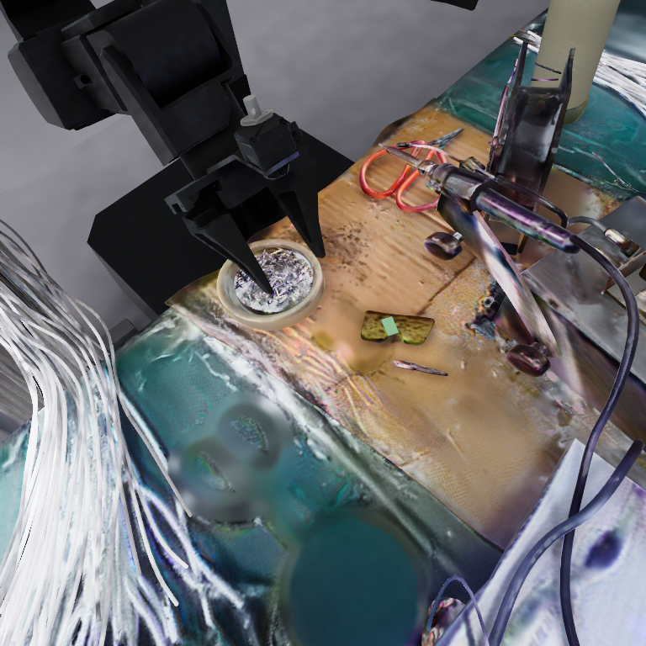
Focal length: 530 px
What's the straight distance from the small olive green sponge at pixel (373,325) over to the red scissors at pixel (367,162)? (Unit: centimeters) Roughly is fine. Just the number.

20

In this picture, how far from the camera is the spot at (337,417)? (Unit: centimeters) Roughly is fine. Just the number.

43

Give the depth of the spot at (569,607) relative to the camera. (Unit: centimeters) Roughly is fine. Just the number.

29

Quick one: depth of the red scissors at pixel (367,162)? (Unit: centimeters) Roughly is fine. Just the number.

56

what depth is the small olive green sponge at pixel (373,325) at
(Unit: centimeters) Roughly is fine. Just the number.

46

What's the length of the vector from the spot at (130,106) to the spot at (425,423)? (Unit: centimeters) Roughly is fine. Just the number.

32

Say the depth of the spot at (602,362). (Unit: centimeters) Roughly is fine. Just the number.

37

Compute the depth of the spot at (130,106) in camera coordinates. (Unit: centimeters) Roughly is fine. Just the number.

37

